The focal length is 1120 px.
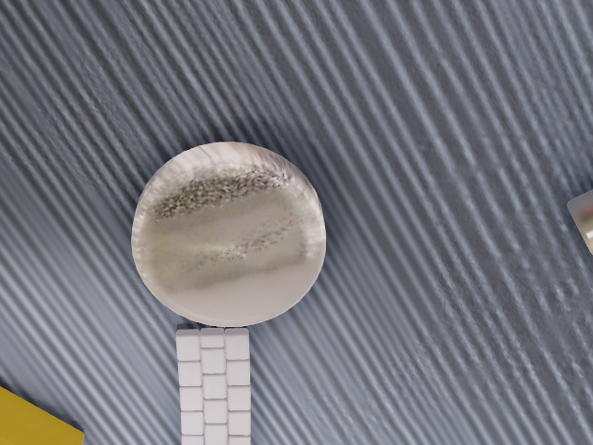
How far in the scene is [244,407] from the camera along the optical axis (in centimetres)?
20.4

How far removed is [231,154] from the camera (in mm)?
178

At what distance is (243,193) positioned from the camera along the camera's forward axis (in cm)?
17.9

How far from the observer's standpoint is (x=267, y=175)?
0.583 feet

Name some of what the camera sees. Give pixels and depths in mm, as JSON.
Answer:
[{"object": "round grey disc", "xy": [212, 249], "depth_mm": 184}]

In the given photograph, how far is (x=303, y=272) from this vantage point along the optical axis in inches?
7.34

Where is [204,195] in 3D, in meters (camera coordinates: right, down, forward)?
(-0.015, -0.004, 0.179)

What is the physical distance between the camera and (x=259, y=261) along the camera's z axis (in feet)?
0.607

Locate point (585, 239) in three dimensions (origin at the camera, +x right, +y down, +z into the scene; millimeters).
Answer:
(46, 3, 183)

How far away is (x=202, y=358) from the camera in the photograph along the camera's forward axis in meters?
0.199

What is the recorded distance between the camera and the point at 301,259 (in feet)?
0.608

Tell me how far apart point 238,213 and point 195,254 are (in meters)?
0.010
